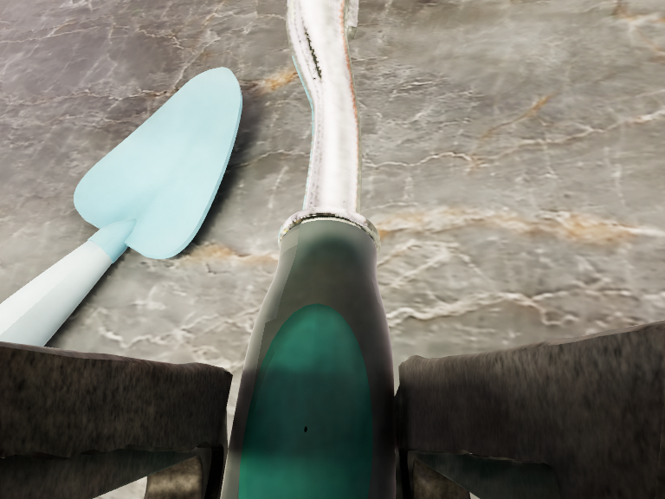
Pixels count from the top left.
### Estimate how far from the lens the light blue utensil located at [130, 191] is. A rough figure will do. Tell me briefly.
Estimated at 0.29 meters.

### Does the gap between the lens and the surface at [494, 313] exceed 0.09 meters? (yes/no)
Yes

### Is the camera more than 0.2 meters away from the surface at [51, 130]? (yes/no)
Yes

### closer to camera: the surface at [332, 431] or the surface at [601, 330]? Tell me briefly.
The surface at [332, 431] is nearer the lens.

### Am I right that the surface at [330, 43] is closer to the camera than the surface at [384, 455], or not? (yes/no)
No

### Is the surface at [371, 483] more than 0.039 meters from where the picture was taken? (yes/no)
Yes

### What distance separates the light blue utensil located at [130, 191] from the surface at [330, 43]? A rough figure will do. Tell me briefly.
About 0.19 meters.

